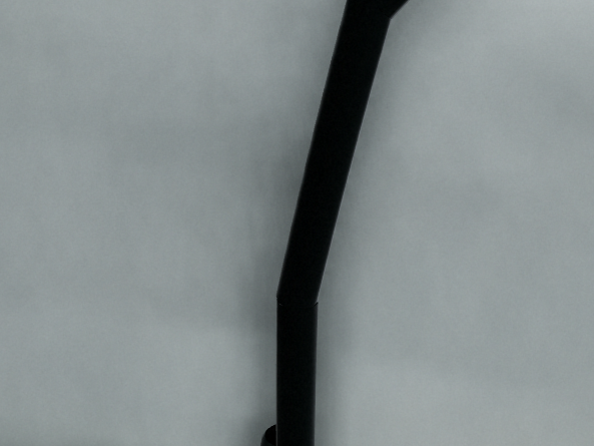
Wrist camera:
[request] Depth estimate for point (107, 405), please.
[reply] 97 mm or so.
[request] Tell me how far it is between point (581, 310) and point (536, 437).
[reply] It's about 17 mm.
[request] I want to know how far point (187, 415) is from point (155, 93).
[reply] 39 mm or so.
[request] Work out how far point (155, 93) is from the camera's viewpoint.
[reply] 84 mm from the camera.
